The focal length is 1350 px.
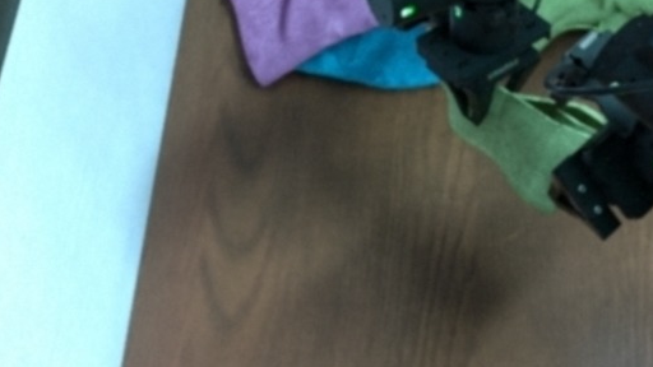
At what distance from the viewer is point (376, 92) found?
1481 millimetres

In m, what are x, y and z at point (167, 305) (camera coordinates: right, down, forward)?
(-0.160, 0.123, 1.363)

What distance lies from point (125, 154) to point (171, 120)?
13.5 cm

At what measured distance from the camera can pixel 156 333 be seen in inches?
52.96

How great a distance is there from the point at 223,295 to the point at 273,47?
0.316 m

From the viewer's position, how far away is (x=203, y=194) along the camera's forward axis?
1.442m

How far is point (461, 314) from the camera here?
1288 millimetres

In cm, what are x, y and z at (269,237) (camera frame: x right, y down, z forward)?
(-5.8, 5.6, 138.9)

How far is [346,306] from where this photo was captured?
131.9cm

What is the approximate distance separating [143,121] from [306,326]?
12.01 inches

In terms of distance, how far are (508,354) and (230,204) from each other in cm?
35.1

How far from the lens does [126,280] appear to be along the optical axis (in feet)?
4.490

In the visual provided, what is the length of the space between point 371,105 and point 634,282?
36.3 centimetres

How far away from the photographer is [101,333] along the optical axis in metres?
1.290

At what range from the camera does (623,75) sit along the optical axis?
2.912 ft

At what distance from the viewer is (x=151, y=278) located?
1388 mm

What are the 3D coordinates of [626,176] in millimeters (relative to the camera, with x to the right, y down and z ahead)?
(223, -5, 993)
